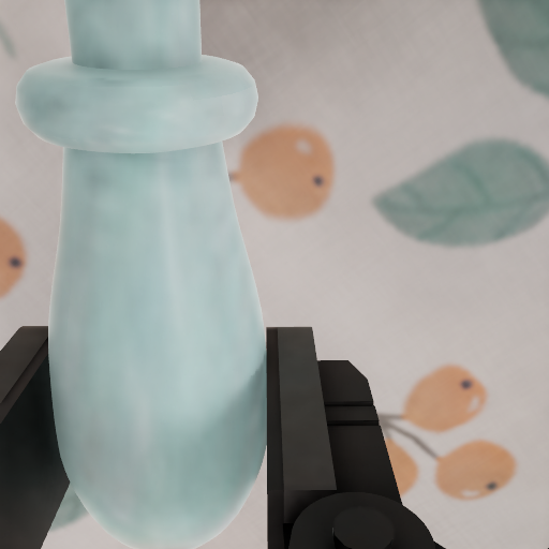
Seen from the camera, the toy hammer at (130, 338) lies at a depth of 0.071 m.
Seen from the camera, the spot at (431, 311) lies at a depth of 0.166 m.
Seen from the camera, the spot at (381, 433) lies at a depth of 0.075 m.
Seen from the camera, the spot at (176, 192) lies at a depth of 0.068 m.
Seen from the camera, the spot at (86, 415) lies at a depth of 0.076 m.
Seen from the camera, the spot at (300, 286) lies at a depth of 0.162 m.
